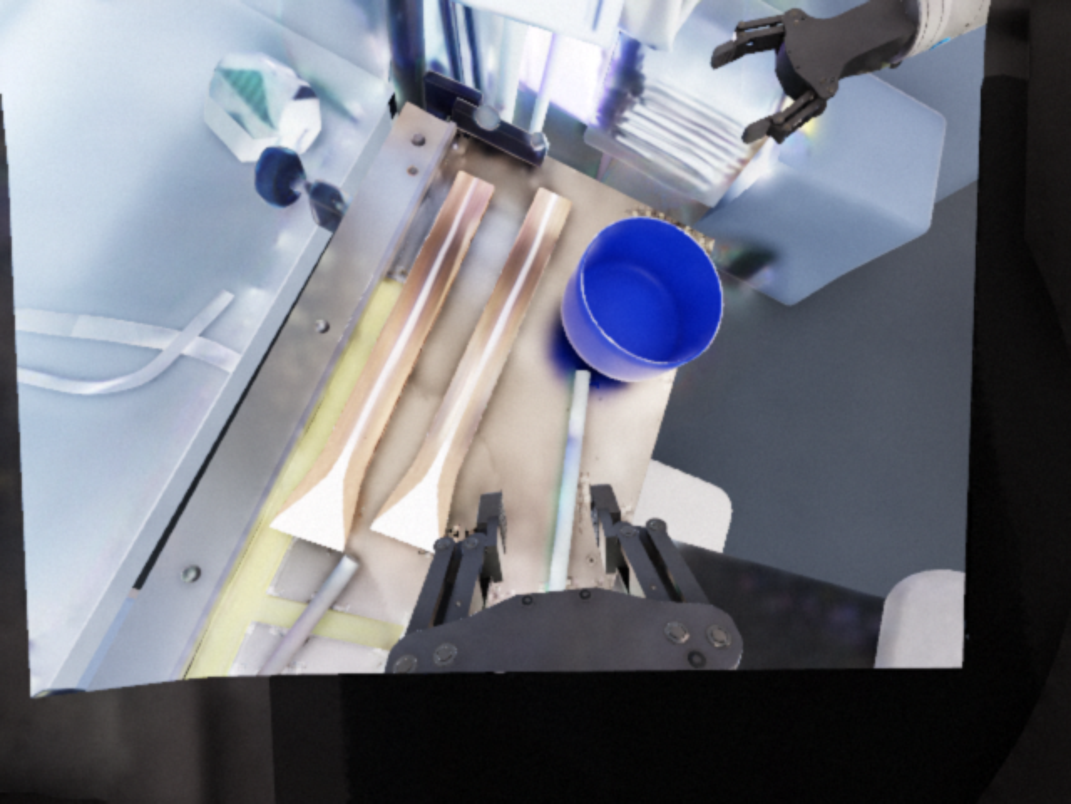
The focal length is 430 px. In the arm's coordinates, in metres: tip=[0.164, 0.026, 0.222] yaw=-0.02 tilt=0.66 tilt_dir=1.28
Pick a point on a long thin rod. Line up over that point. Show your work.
Long thin rod: pixel (305, 627)
Spot straight below the gripper: (498, 489)
Error right in the picture ~ -0.137 m
Error up in the picture ~ -0.079 m
Picture right, in the arm's axes = (cos(yaw), sin(yaw)) = (cos(-0.02), sin(-0.02)) = (1.000, -0.020)
Picture up, in the arm's axes = (-sin(yaw), cos(yaw)) = (0.020, 1.000)
Move = error right * picture right + error up * picture up = -0.137 * (1.000, -0.020) + (-0.079) * (0.020, 1.000) = (-0.139, -0.076) m
New position = tip + move = (0.164, 0.026) + (-0.139, -0.076) = (0.025, -0.050) m
Distance to move = sqrt((-0.139)**2 + (-0.076)**2) = 0.158 m
Lined up before moving (within 0.02 m)? 0.158 >= 0.02, so no
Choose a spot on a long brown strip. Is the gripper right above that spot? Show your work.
Long brown strip: pixel (368, 406)
Spot straight below the gripper: (498, 489)
Error right in the picture ~ -0.093 m
Error up in the picture ~ 0.070 m
Picture right, in the arm's axes = (cos(yaw), sin(yaw)) = (cos(-0.02), sin(-0.02)) = (1.000, -0.020)
Picture up, in the arm's axes = (-sin(yaw), cos(yaw)) = (0.020, 1.000)
Move = error right * picture right + error up * picture up = -0.093 * (1.000, -0.020) + 0.070 * (0.020, 1.000) = (-0.092, 0.072) m
New position = tip + move = (0.164, 0.026) + (-0.092, 0.072) = (0.072, 0.098) m
Distance to move = sqrt((-0.092)**2 + 0.072**2) = 0.117 m
Lined up (within 0.02 m)? 0.117 >= 0.02, so no
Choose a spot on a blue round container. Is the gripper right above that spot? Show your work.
Blue round container: pixel (630, 273)
Spot straight below the gripper: (498, 489)
Error right in the picture ~ 0.133 m
Error up in the picture ~ 0.182 m
Picture right, in the arm's axes = (cos(yaw), sin(yaw)) = (cos(-0.02), sin(-0.02)) = (1.000, -0.020)
Picture up, in the arm's axes = (-sin(yaw), cos(yaw)) = (0.020, 1.000)
Move = error right * picture right + error up * picture up = 0.133 * (1.000, -0.020) + 0.182 * (0.020, 1.000) = (0.137, 0.179) m
New position = tip + move = (0.164, 0.026) + (0.137, 0.179) = (0.301, 0.205) m
Distance to move = sqrt(0.137**2 + 0.179**2) = 0.225 m
Lined up (within 0.02 m)? 0.225 >= 0.02, so no
